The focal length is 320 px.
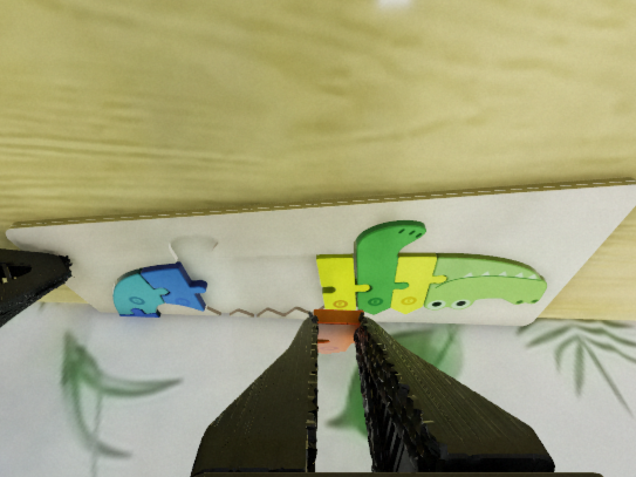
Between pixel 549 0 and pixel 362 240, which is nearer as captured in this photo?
pixel 549 0

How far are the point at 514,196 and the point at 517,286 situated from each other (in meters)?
0.08

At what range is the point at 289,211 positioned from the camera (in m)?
0.16

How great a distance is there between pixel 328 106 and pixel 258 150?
0.04 meters

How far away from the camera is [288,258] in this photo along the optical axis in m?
0.19

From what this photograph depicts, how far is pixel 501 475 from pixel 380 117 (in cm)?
12.0

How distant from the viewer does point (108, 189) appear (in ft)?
0.51

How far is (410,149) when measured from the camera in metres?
0.14

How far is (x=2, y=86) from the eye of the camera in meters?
0.12

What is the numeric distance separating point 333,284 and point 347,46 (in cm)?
12.5

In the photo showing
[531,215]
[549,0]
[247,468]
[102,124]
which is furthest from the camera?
[531,215]

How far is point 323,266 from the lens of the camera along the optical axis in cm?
18.5

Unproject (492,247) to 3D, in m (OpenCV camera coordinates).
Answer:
(0.096, 0.007, 0.179)

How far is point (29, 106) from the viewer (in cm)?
12.8

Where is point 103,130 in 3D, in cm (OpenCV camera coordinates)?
(-8.9, -4.3, 13.5)

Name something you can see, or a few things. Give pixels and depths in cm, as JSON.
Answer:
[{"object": "wooden crocodile puzzle board", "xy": [251, 252], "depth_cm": 18.1}]

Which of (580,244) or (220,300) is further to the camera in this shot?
(220,300)

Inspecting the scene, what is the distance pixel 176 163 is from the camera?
0.15 m
